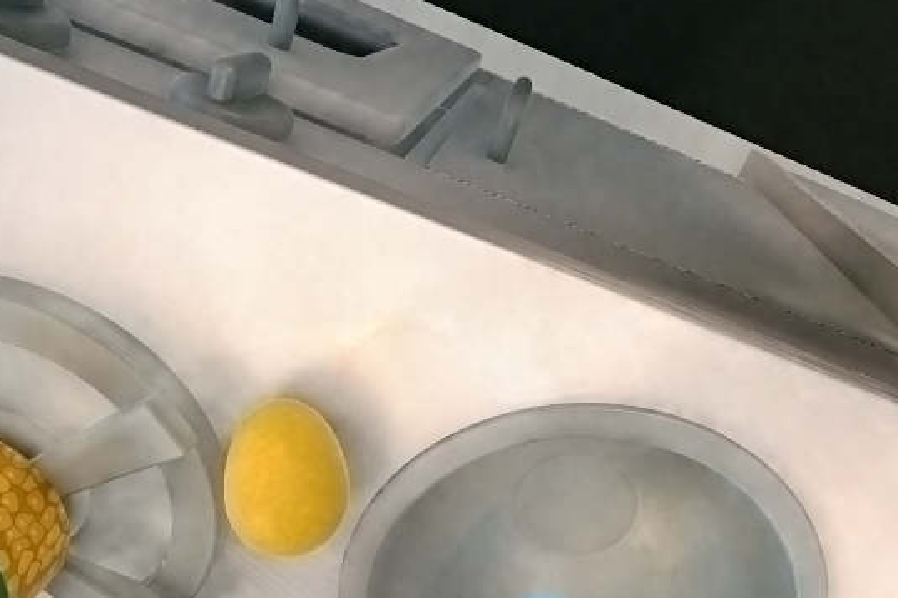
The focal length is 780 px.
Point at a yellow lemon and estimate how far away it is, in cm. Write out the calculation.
Pixel: (288, 495)
Edges: (286, 399), (286, 557)
Apparent size = 557 − 399 = 158 px
True size ≈ 4.2 cm
Depth = focal length × true size / apparent size = 780 × 4.2 / 158 = 20.7 cm
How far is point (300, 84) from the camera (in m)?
0.281
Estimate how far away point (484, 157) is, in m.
0.341
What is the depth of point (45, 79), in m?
0.188
